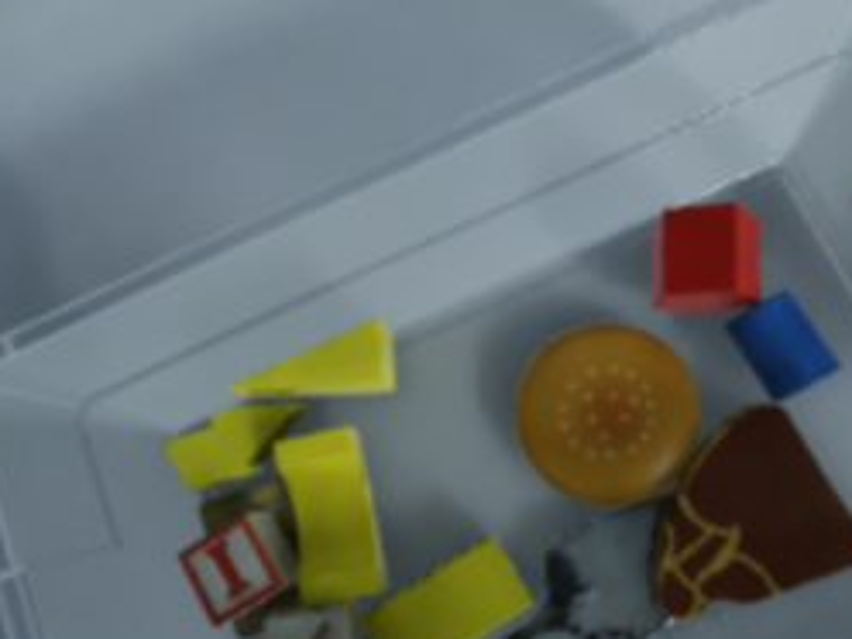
Question: how wide would u say the red block at (726, 269) is
Report lengths in cm. Number only.
Answer: 3.8

Question: From the toy bun at (606, 431), how far is the short blue cylinder at (785, 334)? Report lengths in cm. Number only.
Answer: 7.3

Question: please estimate depth for the toy steak
Report lengths in cm. Number only.
Answer: 30.7

Question: The toy steak: how wide? Report lengths in cm. Number only.
Answer: 7.4

Question: What's the grasp width for the toy bun? Report lengths in cm. Number only.
Answer: 6.9

